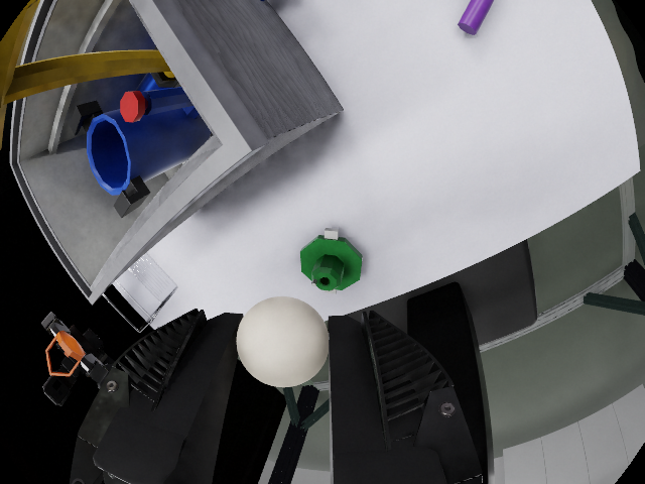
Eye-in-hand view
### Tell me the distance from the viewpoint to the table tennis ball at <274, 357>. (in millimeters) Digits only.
86

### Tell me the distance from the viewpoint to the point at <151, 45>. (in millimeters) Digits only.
132

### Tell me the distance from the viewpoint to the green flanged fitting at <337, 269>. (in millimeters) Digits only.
225

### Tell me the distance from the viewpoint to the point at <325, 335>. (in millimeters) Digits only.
99

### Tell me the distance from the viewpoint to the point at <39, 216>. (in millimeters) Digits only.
117

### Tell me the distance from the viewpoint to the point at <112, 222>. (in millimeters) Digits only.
175

